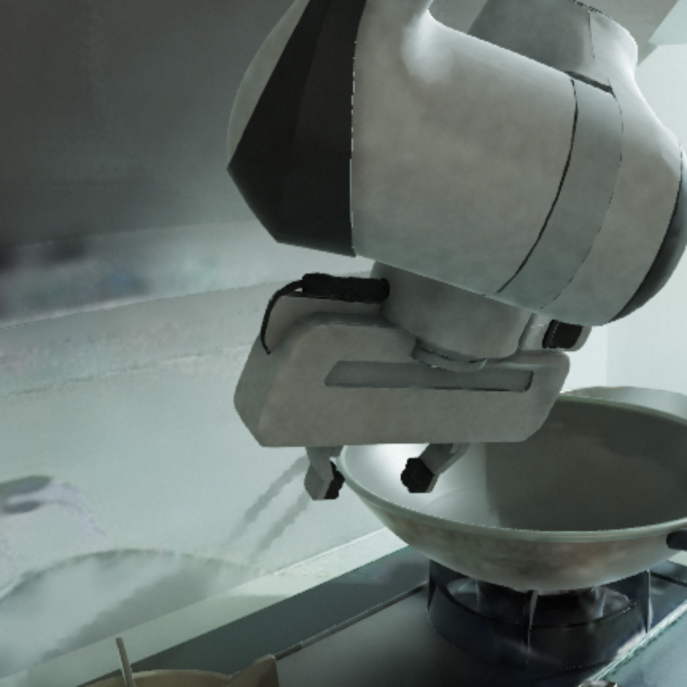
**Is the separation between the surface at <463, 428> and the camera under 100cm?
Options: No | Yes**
Yes

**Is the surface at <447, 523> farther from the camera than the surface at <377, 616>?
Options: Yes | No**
No

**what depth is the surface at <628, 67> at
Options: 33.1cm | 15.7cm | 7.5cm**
33.1cm

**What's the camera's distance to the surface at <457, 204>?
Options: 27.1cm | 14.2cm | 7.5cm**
27.1cm

